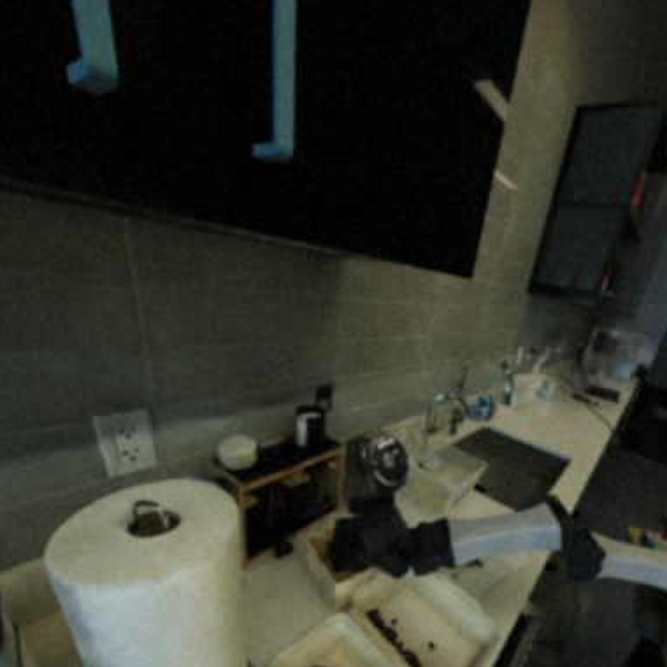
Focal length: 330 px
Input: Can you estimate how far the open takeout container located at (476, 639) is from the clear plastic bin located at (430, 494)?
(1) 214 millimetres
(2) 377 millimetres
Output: 2
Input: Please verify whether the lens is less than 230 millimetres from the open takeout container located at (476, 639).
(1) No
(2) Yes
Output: 1
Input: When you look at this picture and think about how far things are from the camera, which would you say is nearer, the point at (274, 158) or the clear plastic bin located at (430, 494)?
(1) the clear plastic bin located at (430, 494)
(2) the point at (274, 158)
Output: 2
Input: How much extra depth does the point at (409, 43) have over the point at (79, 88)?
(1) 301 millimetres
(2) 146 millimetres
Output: 2
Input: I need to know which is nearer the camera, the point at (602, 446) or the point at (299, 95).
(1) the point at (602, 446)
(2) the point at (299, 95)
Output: 2
